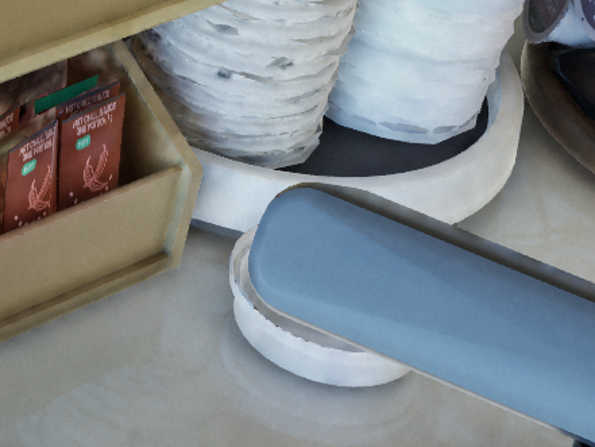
How far into the scene is pixel [409, 16], counting from the camera?
1.55 metres
Pixel [194, 3] or pixel [580, 108], which one's closer?
pixel [194, 3]
Of pixel [352, 300] and pixel [232, 249], which lies nearer to the camera?
pixel [352, 300]
Determine whether pixel [100, 200] is located at a distance greater than 0.7 metres from the camera. Answer yes or no.
yes
Please report the distance between the lens and pixel [4, 291].
1.43 metres
